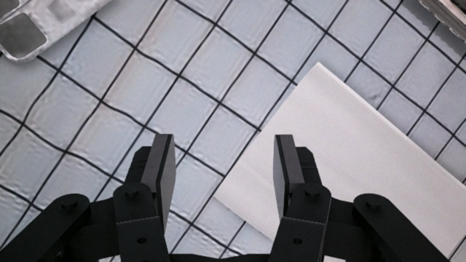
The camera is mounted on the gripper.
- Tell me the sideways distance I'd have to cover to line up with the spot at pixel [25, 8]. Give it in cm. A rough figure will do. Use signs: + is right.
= -14
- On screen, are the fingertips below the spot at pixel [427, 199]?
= no
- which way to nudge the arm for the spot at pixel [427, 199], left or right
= right
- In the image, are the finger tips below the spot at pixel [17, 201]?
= no
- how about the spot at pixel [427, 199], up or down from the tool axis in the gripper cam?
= down
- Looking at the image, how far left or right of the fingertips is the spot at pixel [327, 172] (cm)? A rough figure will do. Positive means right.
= +8
